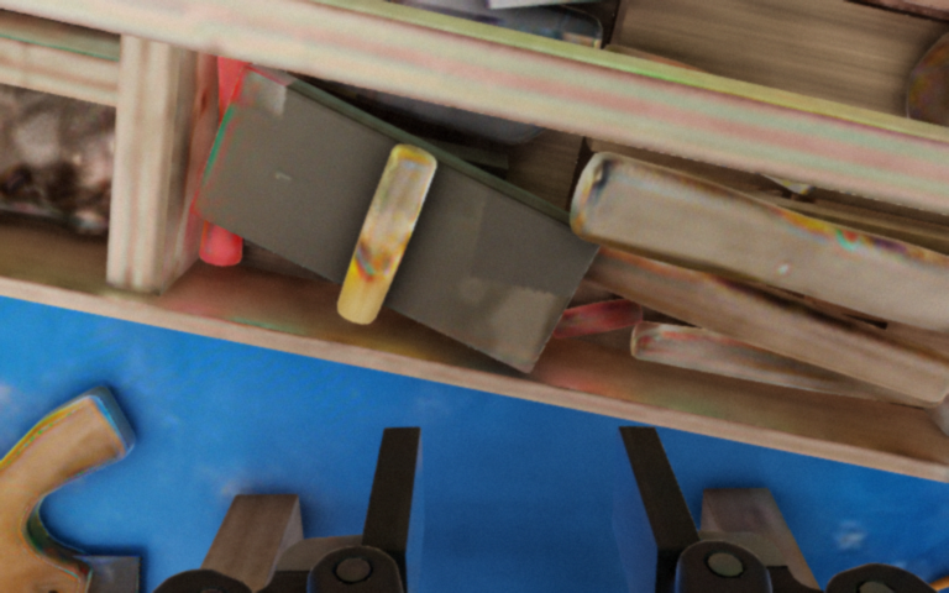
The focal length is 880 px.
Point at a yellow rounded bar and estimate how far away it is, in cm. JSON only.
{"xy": [410, 188], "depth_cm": 31.7}
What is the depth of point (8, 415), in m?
0.459
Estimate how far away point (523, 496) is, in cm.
46.8
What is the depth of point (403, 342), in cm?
36.4
